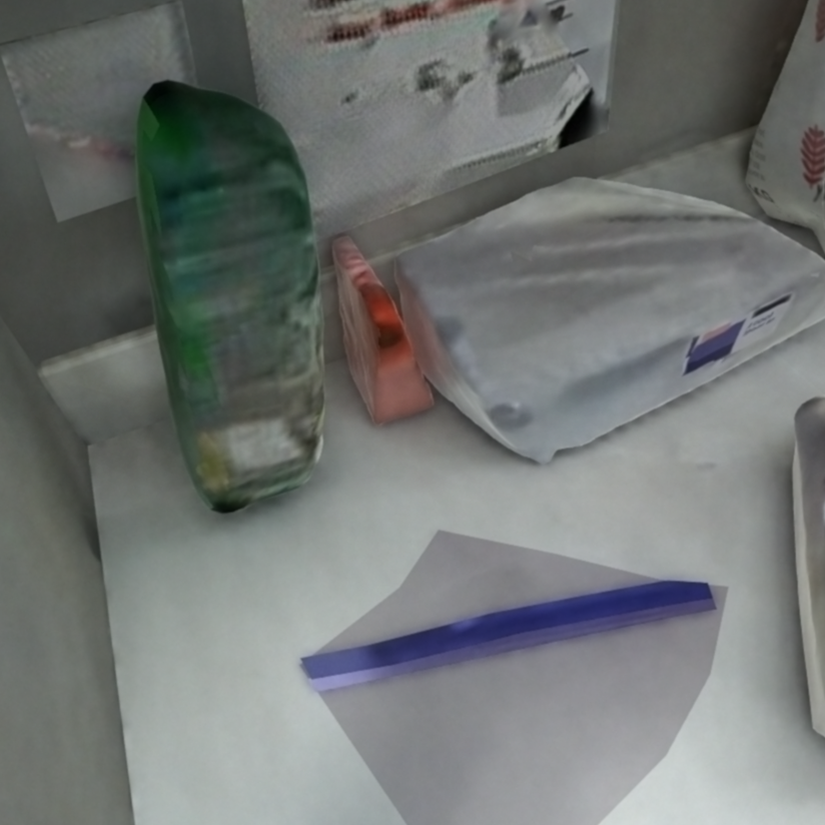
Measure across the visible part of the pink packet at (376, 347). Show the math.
Physical size ≈ 15.9 cm
Opposite edges: (333, 242), (405, 416)
Size in the image = √((405 − 333)² + (416 − 242)²) = 188 px
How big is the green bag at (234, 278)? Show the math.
Physical size ≈ 27.5 cm
Opposite edges: (206, 89), (268, 498)
Size in the image = √((268 − 206)² + (498 − 89)²) = 414 px
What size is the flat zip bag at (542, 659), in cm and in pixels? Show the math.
Physical size ≈ 23.1 cm
Opposite edges: (376, 780), (656, 578)
Size in the image = √((656 − 376)² + (780 − 578)²) = 345 px
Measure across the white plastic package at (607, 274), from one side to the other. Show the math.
Physical size ≈ 19.7 cm
Opposite edges: (563, 181), (668, 401)
Size in the image = √((668 − 563)² + (401 − 181)²) = 244 px
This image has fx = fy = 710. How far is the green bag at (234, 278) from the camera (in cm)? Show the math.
Depth = focal length × physical size / size in the image = 710 × 27.5 / 414 = 47.2 cm
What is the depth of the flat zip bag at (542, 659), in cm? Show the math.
Depth = focal length × physical size / size in the image = 710 × 23.1 / 345 = 47.5 cm
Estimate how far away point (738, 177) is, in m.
0.688
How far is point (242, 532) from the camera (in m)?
0.574
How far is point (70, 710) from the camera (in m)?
0.418
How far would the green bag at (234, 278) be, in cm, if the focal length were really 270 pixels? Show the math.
Depth = focal length × physical size / size in the image = 270 × 27.5 / 414 = 17.9 cm
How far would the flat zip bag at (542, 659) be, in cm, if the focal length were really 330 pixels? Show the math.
Depth = focal length × physical size / size in the image = 330 × 23.1 / 345 = 22.1 cm
